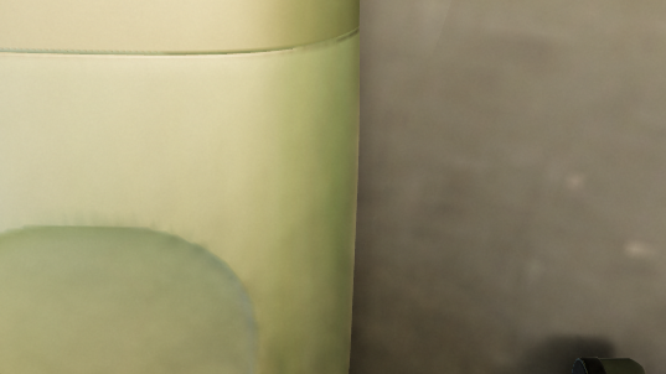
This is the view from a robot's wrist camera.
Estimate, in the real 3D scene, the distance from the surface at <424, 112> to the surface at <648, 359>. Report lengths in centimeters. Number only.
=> 3.8
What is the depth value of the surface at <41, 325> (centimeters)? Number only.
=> 9.5
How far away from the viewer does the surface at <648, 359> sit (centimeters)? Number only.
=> 11.0
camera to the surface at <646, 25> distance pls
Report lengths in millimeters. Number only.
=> 89
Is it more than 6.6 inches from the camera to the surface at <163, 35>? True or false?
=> False
